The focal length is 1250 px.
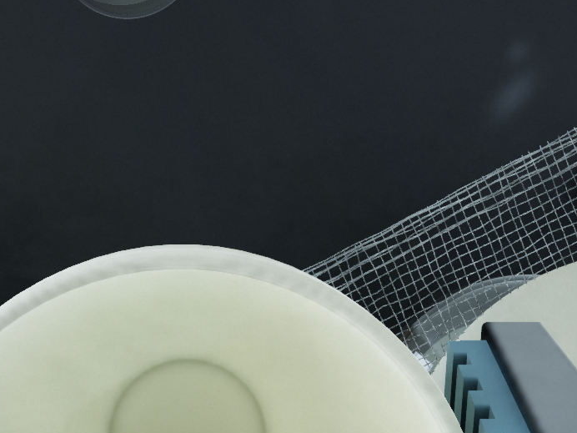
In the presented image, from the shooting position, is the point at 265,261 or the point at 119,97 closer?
the point at 265,261

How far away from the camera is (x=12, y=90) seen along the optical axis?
39.7 cm

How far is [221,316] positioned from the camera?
0.119 metres

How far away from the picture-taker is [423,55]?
0.401 meters

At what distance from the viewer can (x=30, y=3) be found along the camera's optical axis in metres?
0.398

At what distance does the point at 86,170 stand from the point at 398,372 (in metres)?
0.318

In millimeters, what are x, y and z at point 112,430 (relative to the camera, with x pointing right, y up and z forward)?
(-18, -22, 125)

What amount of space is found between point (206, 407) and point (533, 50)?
0.298m

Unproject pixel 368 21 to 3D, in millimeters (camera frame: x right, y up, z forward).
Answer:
(26, 62, 400)

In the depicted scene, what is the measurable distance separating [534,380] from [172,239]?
1.027 ft

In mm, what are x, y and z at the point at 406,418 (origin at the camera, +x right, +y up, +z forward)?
(9, -16, 99)

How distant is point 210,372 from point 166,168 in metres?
0.276

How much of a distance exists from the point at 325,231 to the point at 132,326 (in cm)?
28.2

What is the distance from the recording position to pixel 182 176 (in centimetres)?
39.8

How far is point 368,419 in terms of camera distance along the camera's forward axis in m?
0.111

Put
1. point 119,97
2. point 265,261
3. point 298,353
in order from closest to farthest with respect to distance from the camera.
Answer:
point 265,261
point 298,353
point 119,97

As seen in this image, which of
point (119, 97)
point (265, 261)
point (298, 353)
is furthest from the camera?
point (119, 97)

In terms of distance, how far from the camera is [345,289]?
0.400 meters

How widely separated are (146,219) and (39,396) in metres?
0.285

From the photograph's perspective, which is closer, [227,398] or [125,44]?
[227,398]

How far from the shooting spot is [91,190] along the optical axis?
0.398m

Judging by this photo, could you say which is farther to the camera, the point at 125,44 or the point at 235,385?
the point at 125,44

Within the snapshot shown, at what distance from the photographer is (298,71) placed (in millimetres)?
400
